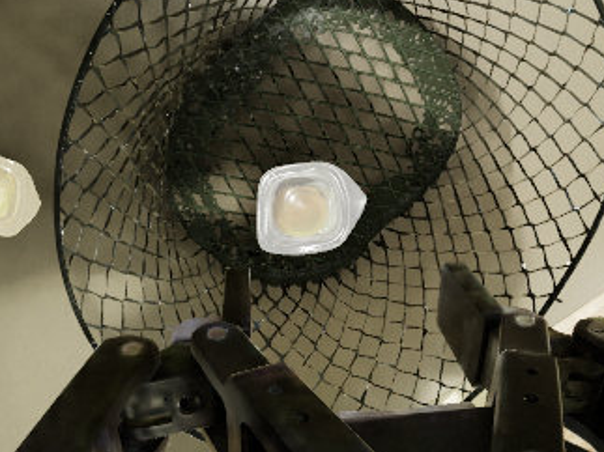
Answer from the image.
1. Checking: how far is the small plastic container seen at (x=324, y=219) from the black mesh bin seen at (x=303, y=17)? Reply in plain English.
Straight-line distance, the small plastic container seen at (x=324, y=219) to the black mesh bin seen at (x=303, y=17): 3.6 inches.
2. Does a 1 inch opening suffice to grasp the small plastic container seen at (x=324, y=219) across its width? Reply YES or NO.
NO.
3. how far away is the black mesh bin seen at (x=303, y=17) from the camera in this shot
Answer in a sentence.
As far as I can tell, the black mesh bin seen at (x=303, y=17) is 9.2 inches from the camera.
